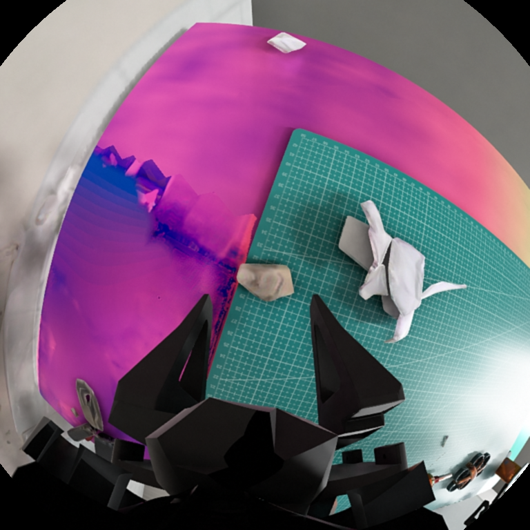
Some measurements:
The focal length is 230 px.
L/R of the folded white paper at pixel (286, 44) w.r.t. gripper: Right.
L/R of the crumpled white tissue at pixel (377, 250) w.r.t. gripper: Right.
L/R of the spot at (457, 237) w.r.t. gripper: Right.
